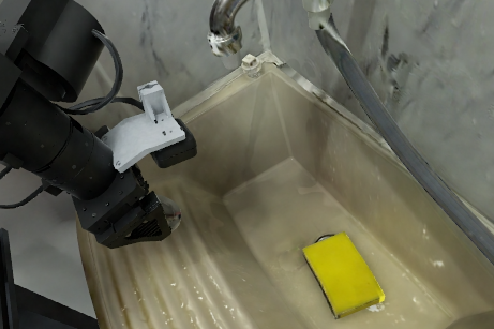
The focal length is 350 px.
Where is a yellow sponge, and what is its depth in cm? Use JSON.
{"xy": [344, 293], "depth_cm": 51.1}
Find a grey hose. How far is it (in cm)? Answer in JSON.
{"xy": [424, 177], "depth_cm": 31.2}
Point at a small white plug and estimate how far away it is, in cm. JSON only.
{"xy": [248, 62], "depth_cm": 53.2}
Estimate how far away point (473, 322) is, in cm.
39.1
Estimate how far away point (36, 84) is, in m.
0.27
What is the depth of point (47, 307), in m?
0.58
